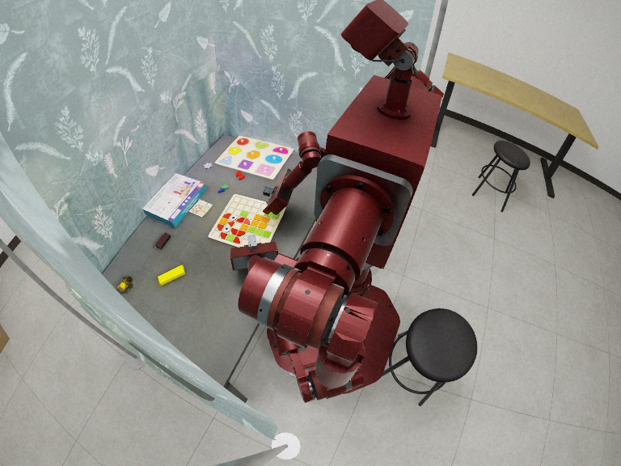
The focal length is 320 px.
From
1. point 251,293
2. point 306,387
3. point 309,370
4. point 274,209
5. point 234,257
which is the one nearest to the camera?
point 251,293

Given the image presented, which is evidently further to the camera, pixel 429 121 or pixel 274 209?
pixel 274 209

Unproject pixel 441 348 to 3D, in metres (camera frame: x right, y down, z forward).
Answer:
(0.522, 0.458, 1.125)

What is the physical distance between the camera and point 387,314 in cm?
145.5

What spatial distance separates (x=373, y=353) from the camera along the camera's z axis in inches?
52.55

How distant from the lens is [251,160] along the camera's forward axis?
4.333 feet

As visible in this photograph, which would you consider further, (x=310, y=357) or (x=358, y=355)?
(x=310, y=357)

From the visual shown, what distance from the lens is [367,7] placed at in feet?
1.253

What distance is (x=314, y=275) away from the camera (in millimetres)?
395

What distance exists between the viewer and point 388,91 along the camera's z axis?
1.688ft

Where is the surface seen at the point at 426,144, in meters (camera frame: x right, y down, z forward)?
(0.193, -0.147, 0.487)

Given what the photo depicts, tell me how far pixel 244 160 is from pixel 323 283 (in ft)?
3.456

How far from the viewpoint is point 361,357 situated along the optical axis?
1.555ft

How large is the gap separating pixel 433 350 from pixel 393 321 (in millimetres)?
327

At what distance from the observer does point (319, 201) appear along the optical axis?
1.817ft

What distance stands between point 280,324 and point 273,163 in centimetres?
103.8

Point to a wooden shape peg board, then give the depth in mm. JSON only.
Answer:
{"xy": [267, 150], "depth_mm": 1365}

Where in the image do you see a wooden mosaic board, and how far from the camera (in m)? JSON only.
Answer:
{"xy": [234, 205], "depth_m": 1.165}

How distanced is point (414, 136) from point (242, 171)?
0.913 m
